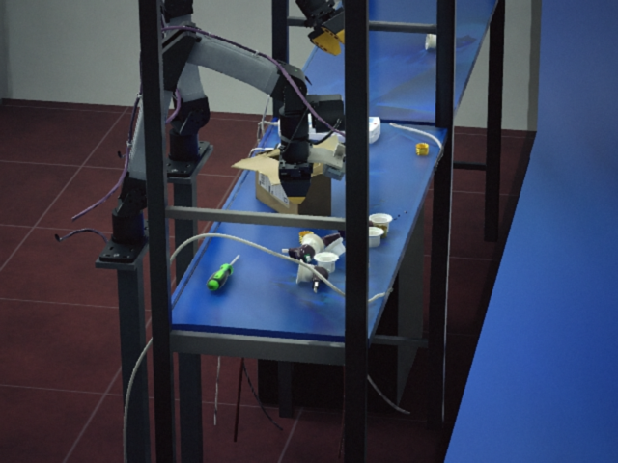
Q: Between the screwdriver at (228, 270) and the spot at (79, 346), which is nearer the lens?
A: The screwdriver at (228, 270)
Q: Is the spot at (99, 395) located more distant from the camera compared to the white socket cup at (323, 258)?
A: Yes
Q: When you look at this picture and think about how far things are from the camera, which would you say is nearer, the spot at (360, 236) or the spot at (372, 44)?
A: The spot at (360, 236)
